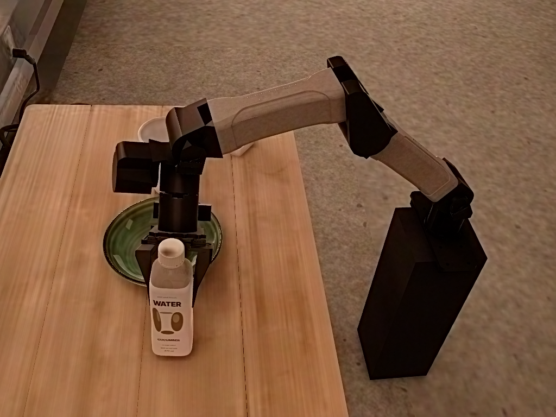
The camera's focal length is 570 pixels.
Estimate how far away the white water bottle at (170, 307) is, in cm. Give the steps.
Actual span ~ 5.5 cm
Opposite edges: (150, 307), (191, 307)
Span in the image = 191 - 150 = 41 px
Depth = focal length * actual span / span in the image = 570 * 5.5 / 41 = 76.5 cm
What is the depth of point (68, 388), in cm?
82.7
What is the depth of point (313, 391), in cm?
85.2
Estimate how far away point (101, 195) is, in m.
1.10
